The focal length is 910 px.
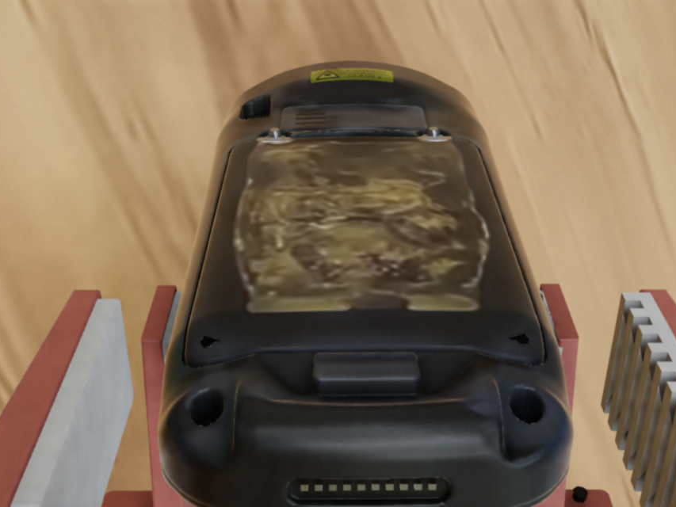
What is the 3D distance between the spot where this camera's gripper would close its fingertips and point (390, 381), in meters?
0.009

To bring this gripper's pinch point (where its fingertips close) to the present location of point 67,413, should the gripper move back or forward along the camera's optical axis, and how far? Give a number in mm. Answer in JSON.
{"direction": "back", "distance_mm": 27}

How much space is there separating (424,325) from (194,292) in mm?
43

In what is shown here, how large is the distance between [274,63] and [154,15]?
0.046 m

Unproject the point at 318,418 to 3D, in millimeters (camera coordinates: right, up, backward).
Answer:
(-3, -24, -131)

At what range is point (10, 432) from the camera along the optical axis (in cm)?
10.2

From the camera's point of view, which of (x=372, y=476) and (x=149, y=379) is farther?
(x=149, y=379)

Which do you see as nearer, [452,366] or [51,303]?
[452,366]

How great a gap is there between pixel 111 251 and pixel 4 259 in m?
0.041

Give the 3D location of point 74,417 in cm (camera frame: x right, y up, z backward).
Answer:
(-3.1, -1.9, -10.5)

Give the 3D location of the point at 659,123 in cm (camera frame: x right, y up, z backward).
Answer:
(11.9, 4.8, -33.5)

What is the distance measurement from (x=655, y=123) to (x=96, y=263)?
21.7cm

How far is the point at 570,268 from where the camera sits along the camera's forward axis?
1.146ft

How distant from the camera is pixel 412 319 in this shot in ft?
0.486

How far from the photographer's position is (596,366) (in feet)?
1.181

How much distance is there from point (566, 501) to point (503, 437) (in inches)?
4.17

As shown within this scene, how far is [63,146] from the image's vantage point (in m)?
0.335

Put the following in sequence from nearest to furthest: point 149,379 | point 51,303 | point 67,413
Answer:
point 67,413 → point 149,379 → point 51,303

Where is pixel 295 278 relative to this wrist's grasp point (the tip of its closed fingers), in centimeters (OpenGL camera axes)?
(-1.2, 0.9, -2.7)

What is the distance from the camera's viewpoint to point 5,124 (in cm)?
33.3

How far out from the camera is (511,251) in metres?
0.171

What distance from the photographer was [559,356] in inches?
5.99

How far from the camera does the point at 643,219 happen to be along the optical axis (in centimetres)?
34.5

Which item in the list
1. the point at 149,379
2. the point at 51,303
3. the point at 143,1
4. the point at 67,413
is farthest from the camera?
the point at 51,303

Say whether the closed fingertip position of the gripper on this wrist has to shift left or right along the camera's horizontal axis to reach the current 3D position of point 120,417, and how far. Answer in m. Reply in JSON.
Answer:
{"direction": "left", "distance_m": 0.035}

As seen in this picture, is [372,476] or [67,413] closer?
[67,413]

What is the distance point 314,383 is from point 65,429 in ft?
0.148
